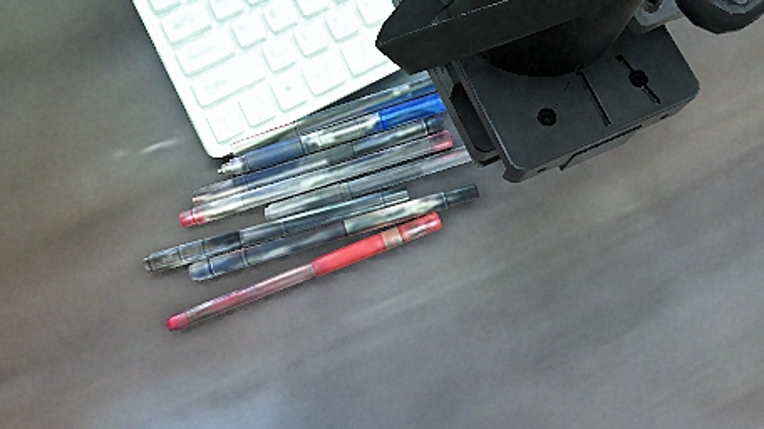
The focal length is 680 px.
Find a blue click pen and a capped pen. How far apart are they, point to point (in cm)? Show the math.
Blue click pen: at (237, 166), depth ≈ 36.2 cm
Capped pen: at (255, 235), depth ≈ 35.2 cm
Gap in the image plane ≈ 3.8 cm
Depth gap = 36.2 − 35.2 = 1.0 cm
Total distance = √(gap in the image plane² + depth gap²) = √(3.8² + 1.0²) = 3.9 cm
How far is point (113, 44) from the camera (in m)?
0.39
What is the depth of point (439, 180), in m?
0.36
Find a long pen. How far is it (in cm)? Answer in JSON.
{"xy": [376, 101], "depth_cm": 36.7}
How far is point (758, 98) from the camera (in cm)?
36.8
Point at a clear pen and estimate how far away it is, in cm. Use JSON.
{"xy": [278, 208], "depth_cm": 35.5}
